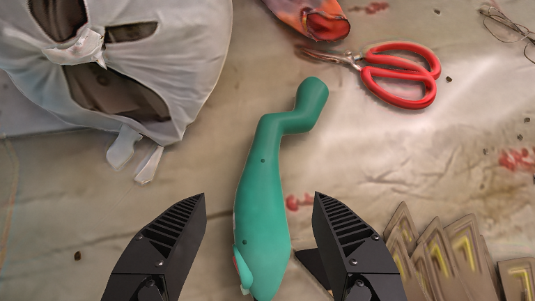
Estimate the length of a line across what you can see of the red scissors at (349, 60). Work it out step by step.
True size ~ 17.9 cm
Opposite edges: (299, 48), (435, 82)
Apparent size = sqrt((435 - 299)**2 + (82 - 48)**2) = 140 px
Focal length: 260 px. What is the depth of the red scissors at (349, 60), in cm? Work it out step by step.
Distance = focal length * true size / apparent size = 260 * 17.9 / 140 = 33.2 cm
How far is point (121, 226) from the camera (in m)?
0.26
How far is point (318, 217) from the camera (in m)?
0.15
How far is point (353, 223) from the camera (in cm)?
13.7
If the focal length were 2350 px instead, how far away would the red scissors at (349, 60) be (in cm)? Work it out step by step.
Distance = focal length * true size / apparent size = 2350 * 17.9 / 140 = 300.5 cm
